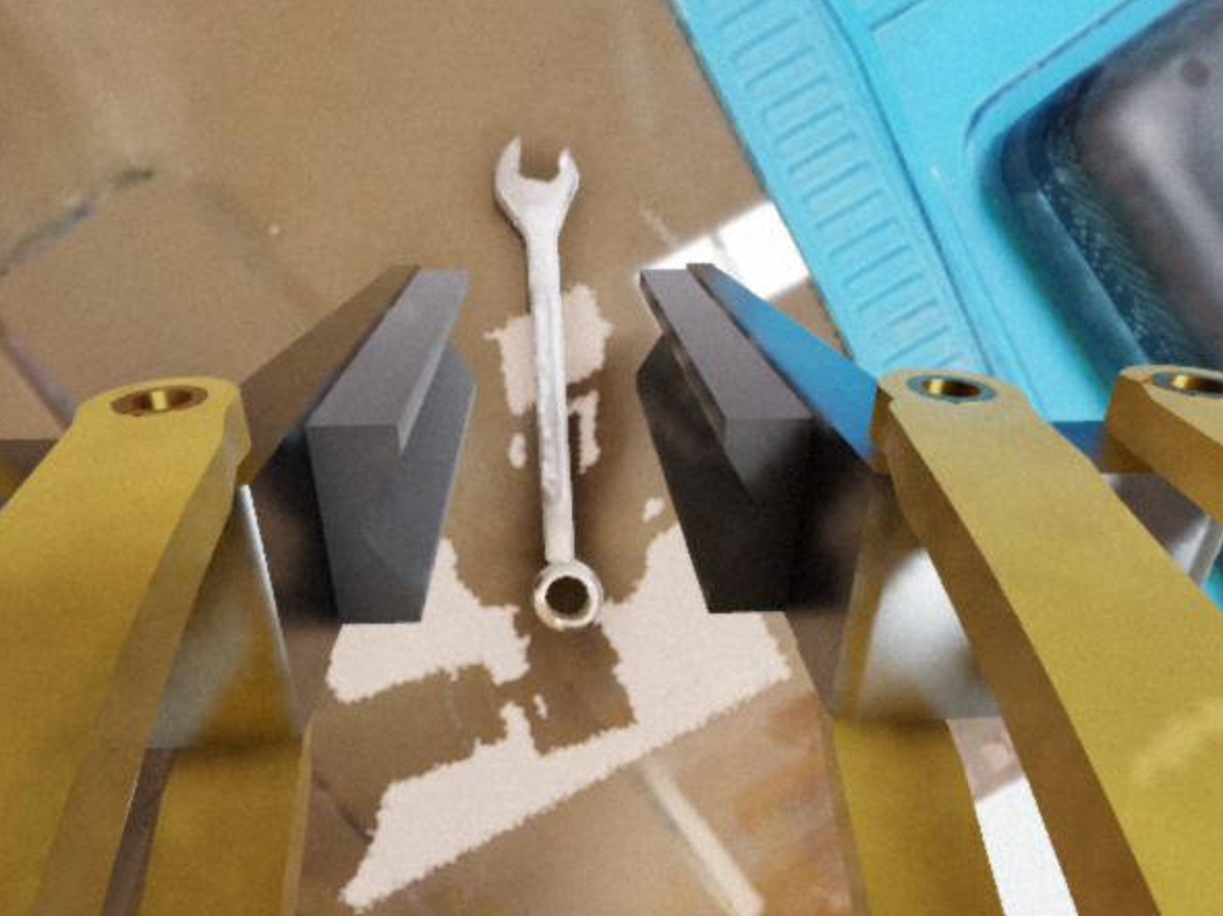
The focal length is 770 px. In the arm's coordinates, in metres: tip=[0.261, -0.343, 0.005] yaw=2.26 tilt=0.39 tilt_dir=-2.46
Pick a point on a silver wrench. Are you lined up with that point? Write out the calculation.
Silver wrench: pixel (533, 197)
Going straight down, the gripper lands at: (554, 354)
Error right in the image ≈ -0.003 m
Error up in the image ≈ 0.031 m
Image right, in the arm's axes = (cos(yaw), sin(yaw)) = (cos(2.26), sin(2.26)) = (-0.636, 0.772)
Image up, in the arm's axes = (-sin(yaw), cos(yaw)) = (-0.772, -0.636)
Move = error right × image right + error up × image up = -0.003 × (-0.636, 0.772) + 0.031 × (-0.772, -0.636) = (-0.022, -0.022) m
Goal = tip + move = (0.261, -0.343) + (-0.022, -0.022) = (0.239, -0.365) m
Length of the move = √((-0.022)² + (-0.022)²) = 0.031 m
Lined up (within 0.02 m)? 0.031 ≥ 0.02, so no
